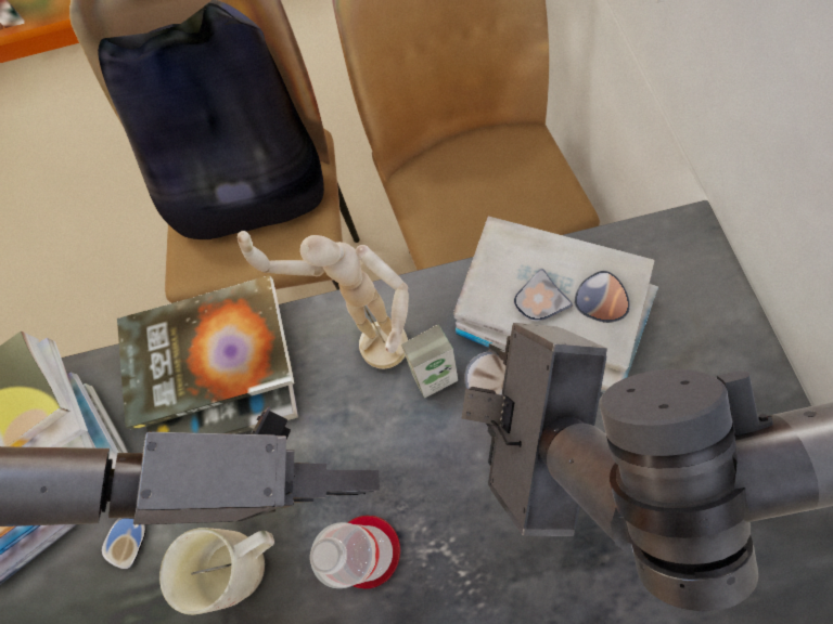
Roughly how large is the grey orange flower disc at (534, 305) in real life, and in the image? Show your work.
Physical size ~ 5.9 cm
Opposite edges: (522, 316), (557, 287)
Apparent size = sqrt((557 - 522)**2 + (316 - 287)**2) = 45 px
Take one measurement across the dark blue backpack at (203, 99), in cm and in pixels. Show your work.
Physical size ~ 40.2 cm
Opposite edges: (173, 23), (255, 228)
Apparent size = sqrt((255 - 173)**2 + (228 - 23)**2) = 221 px
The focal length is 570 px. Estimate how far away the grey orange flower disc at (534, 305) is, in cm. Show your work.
Distance from the camera = focal length * physical size / apparent size = 570 * 5.9 / 45 = 74.7 cm
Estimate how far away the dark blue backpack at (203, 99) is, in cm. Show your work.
Distance from the camera = focal length * physical size / apparent size = 570 * 40.2 / 221 = 103.7 cm
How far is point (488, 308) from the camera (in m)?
0.750
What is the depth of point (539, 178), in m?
1.228
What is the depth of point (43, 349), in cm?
79.5
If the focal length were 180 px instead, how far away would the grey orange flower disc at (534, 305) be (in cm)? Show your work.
Distance from the camera = focal length * physical size / apparent size = 180 * 5.9 / 45 = 23.6 cm
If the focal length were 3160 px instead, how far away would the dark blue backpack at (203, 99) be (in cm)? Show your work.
Distance from the camera = focal length * physical size / apparent size = 3160 * 40.2 / 221 = 574.8 cm
